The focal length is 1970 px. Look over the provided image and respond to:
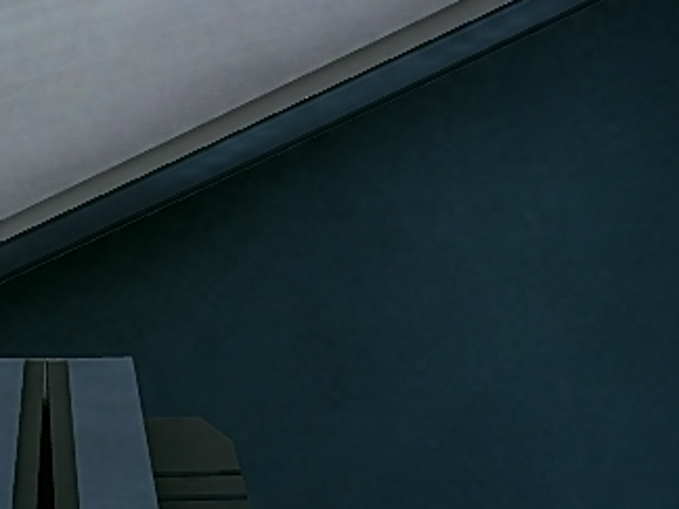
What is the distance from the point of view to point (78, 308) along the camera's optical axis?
0.963 feet

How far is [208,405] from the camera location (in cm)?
30.0

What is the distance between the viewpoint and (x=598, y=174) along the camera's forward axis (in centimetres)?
29.8

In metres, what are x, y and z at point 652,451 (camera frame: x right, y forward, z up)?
(0.047, 0.311, -0.030)

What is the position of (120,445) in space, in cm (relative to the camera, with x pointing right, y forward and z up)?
(-1.5, 13.6, -1.3)

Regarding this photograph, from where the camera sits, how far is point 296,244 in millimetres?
295

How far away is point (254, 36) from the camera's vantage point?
0.953 ft

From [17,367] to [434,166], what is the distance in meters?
0.151

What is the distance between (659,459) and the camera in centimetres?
31.1

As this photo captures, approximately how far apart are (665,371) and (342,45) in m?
0.070

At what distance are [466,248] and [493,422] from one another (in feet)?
0.091

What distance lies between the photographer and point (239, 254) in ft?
0.965

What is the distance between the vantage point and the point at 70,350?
295mm

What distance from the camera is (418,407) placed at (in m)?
0.304

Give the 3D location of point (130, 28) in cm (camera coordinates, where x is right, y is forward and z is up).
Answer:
(-3.0, 28.8, 3.3)
